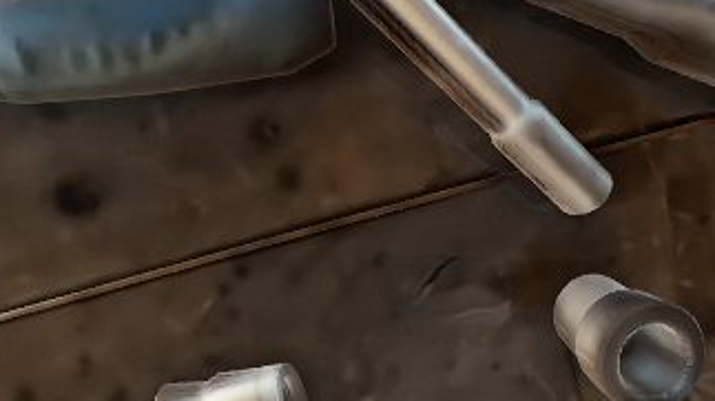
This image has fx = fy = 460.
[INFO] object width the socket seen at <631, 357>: 2.9 centimeters
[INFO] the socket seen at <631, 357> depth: 14.4 centimeters
